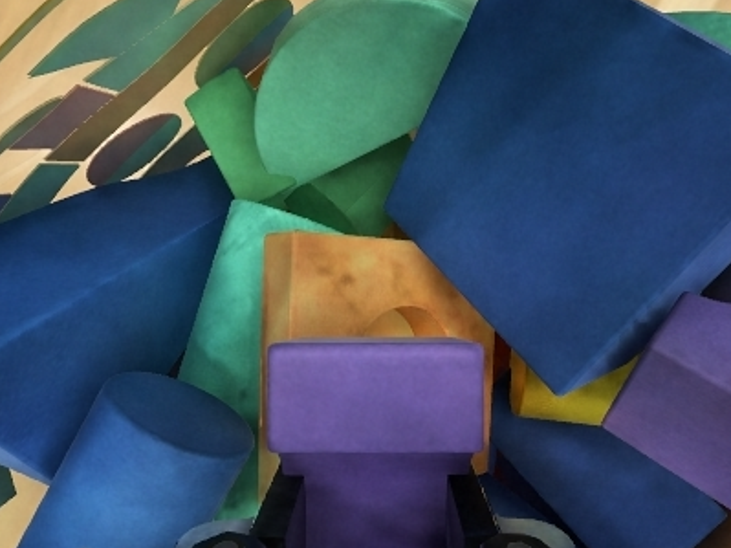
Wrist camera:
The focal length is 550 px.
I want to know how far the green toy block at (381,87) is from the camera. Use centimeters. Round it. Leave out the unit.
14
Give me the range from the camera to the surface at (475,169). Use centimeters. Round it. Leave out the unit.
14
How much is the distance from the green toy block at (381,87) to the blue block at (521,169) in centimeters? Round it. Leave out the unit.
4
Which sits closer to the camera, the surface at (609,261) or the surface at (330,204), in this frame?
surface at (609,261)
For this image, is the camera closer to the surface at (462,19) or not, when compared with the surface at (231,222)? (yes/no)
yes
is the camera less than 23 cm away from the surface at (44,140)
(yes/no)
yes
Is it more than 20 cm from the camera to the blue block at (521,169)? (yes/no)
no
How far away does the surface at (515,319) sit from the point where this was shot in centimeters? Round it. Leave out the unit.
13
